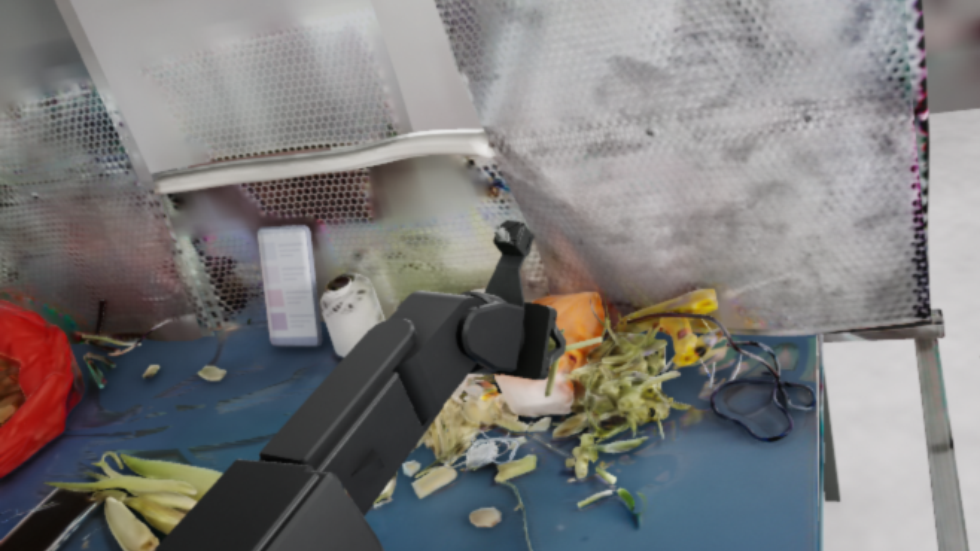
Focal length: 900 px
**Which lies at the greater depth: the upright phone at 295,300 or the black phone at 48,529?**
The upright phone.

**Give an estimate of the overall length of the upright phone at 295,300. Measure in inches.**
6.4 inches.

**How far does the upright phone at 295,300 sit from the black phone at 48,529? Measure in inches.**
14.7 inches.

